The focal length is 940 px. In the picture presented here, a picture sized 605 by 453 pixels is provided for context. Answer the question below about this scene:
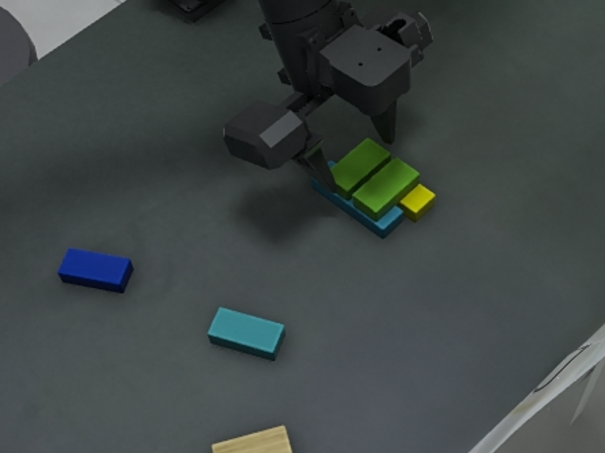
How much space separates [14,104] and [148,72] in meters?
0.13

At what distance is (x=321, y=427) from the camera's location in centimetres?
69.7

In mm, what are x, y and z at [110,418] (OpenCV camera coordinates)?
(-146, 147, 712)

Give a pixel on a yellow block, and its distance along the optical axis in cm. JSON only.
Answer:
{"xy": [420, 198], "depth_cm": 79.5}

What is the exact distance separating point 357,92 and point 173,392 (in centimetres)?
26.8

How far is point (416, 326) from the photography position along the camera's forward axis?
0.74 m

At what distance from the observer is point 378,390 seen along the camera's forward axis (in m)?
0.71

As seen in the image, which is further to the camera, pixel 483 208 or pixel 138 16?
pixel 138 16

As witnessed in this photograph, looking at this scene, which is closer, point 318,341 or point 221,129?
point 318,341

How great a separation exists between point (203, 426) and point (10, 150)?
0.34 meters

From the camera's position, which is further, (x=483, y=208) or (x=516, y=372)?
(x=483, y=208)

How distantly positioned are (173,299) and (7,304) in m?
0.14

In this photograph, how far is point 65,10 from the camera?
6.847 feet

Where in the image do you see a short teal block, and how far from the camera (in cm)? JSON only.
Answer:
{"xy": [255, 334], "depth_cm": 72.9}

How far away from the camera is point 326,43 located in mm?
697

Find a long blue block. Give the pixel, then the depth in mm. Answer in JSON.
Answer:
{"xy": [382, 230], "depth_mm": 780}

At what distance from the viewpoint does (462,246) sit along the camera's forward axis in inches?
30.82

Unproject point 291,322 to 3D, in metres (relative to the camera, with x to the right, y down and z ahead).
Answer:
(-0.009, 0.077, 0.751)

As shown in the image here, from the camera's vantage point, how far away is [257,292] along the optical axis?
0.77m

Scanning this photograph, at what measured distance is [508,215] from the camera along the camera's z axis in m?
0.80
